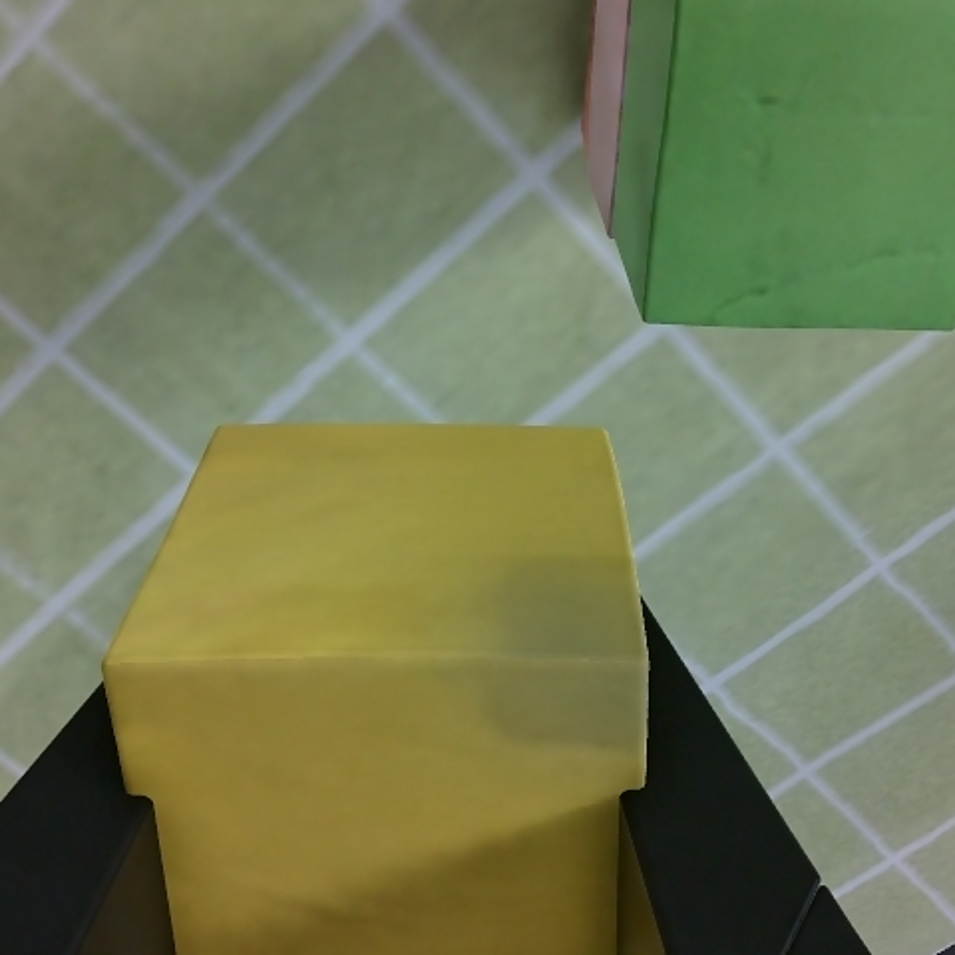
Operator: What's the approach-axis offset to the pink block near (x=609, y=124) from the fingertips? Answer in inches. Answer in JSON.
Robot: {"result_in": 3.0}
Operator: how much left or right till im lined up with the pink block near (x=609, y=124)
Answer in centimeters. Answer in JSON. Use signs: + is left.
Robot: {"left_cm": -2.4}
